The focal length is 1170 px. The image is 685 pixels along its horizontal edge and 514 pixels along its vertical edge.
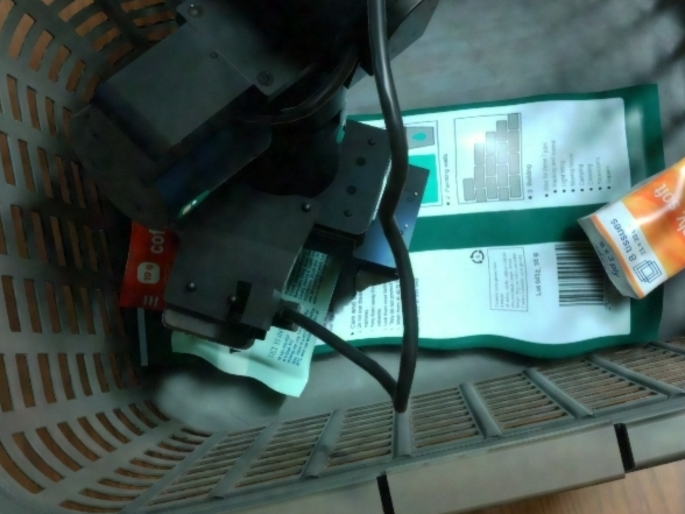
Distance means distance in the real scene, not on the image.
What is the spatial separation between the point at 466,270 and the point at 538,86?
118mm

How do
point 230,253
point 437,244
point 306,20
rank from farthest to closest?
point 437,244 > point 230,253 > point 306,20

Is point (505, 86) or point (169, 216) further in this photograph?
point (505, 86)

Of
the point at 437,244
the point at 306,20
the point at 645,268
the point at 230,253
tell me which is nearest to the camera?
the point at 306,20

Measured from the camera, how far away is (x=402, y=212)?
1.954ft

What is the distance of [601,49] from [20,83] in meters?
0.327

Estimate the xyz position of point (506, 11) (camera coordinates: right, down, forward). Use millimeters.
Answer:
(97, -145, 689)

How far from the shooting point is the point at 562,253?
65.9 centimetres

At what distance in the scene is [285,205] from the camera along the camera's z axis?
560mm

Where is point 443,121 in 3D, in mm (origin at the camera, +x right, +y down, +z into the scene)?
(58, -77, 669)

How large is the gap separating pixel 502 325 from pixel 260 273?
0.173 m

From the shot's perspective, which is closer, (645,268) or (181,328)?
(181,328)

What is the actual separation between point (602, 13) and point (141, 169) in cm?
34.5

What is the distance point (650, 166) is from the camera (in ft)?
2.173

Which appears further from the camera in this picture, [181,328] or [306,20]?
[181,328]

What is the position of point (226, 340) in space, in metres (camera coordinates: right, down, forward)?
(-0.054, 0.039, 0.549)

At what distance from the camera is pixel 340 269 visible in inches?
26.34

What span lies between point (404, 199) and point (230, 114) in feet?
0.524

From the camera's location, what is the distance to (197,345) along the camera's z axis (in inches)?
25.79

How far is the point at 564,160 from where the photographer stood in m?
0.668

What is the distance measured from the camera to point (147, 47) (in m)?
0.682

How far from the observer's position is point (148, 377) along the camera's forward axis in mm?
675

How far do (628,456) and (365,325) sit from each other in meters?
0.268
